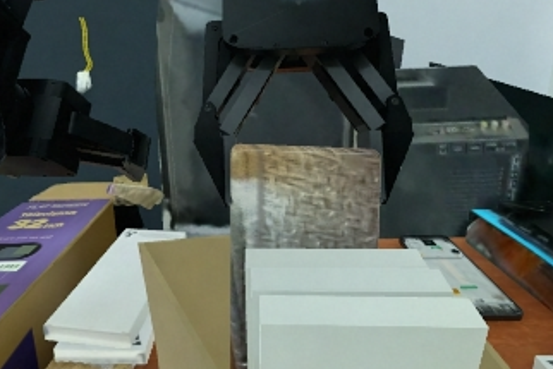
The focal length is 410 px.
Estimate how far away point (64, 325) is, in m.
0.371
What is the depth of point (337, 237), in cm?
21.8
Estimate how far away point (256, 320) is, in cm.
18.0
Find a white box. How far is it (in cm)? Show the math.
Position in the image: (419, 366)
Edge pixels: (259, 349), (482, 352)
Apparent span = √((482 − 259)² + (352 − 349)²) = 223 px
True span ≈ 8.4 cm
Depth = focal length × true span ÷ apparent span = 410 × 8.4 ÷ 223 = 15.4 cm
